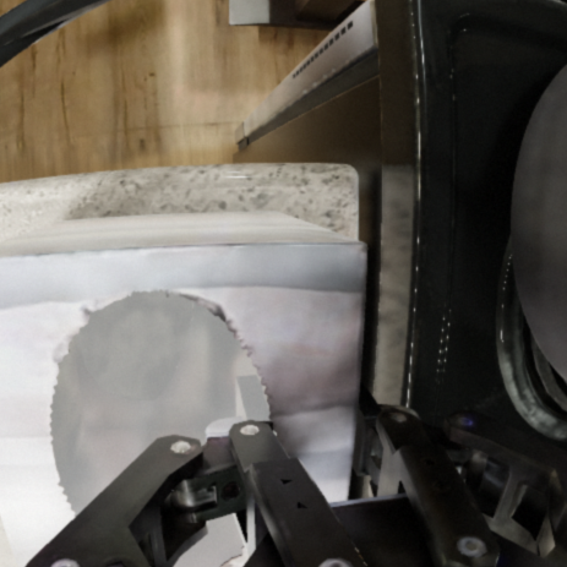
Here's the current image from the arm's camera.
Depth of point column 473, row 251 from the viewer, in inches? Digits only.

8.6

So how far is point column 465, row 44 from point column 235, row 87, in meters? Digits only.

0.912

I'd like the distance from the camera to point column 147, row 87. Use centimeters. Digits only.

98.9

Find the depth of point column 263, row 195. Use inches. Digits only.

9.6

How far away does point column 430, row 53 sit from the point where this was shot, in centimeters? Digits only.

18.5

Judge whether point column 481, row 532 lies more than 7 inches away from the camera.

no

